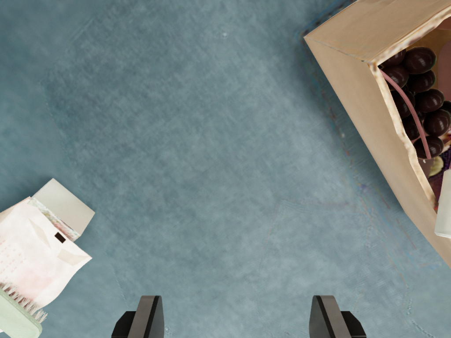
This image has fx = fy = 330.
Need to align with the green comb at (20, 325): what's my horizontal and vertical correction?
left: 21 cm; down: 17 cm
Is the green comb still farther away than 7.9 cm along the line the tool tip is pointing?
yes
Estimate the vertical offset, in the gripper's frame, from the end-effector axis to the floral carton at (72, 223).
down: 8 cm
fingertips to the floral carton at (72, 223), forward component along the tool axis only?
roughly 19 cm
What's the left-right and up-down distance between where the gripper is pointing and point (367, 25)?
right: 8 cm; up: 10 cm
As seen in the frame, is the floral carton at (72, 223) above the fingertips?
yes
